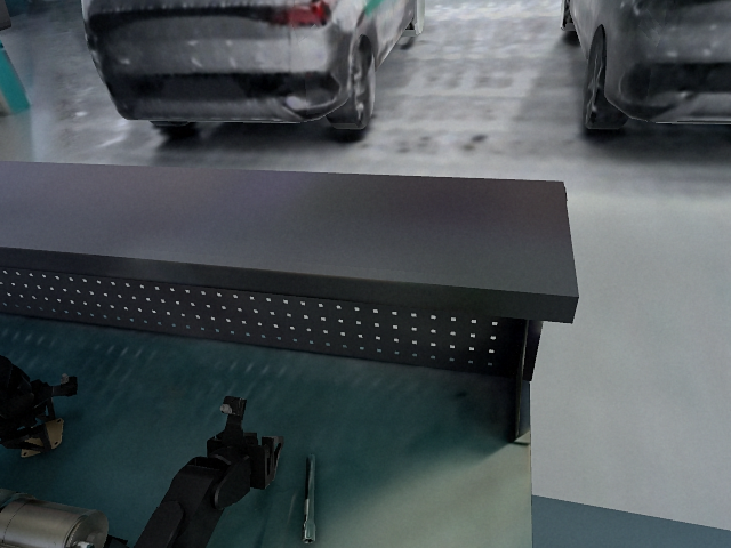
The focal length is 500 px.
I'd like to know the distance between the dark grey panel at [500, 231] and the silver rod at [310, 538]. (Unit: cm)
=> 54.1 cm
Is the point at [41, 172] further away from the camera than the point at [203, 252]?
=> yes
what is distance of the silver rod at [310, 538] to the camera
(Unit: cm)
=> 76.0 cm
